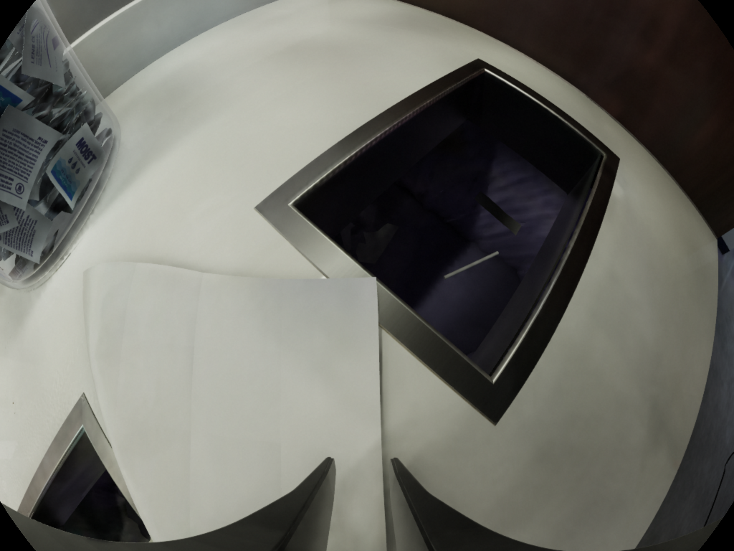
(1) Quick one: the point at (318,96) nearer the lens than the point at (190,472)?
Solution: Nope
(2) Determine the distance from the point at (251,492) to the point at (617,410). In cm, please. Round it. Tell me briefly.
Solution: Approximately 22 cm.
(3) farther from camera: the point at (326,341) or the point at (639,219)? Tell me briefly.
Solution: The point at (639,219).
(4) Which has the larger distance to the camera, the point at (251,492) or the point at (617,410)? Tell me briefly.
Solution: The point at (617,410) is farther.
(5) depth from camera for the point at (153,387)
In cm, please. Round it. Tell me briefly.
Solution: 12 cm.
